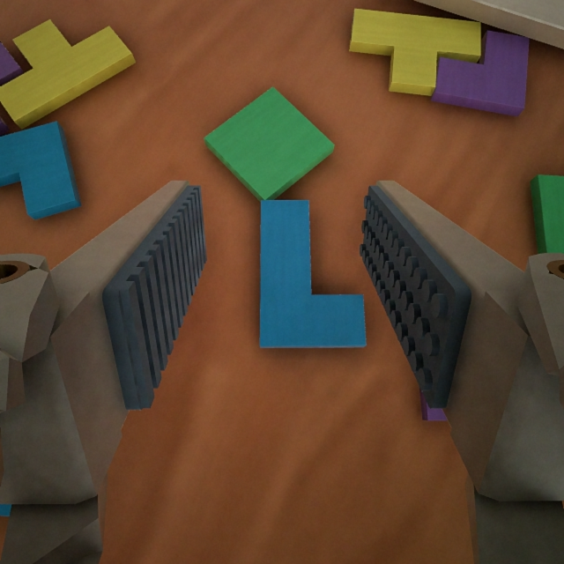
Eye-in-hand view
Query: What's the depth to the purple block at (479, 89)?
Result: 14.0 centimetres
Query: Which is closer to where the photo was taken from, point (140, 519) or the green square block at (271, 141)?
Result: Point (140, 519)
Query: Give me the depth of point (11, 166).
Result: 13.1 centimetres
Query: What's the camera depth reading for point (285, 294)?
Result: 12.0 centimetres
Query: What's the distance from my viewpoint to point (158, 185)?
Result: 13.5 centimetres
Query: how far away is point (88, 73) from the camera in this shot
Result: 14.0 centimetres
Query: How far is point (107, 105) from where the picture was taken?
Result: 14.3 centimetres
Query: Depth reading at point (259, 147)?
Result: 13.3 centimetres
